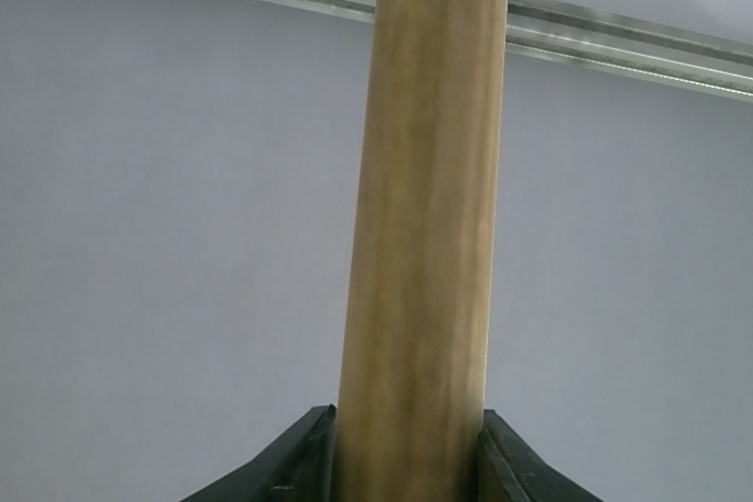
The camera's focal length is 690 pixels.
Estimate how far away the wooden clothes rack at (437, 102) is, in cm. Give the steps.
Physical size ≈ 2.7 cm
Edges: (351, 258), (491, 266)
Size in the image = √((491 - 351)² + (266 - 258)²) = 140 px
Depth = focal length · physical size / size in the image = 690 · 2.7 / 140 = 13.3 cm
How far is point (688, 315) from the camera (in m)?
0.47
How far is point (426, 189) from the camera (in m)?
0.13
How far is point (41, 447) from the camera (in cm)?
36.7
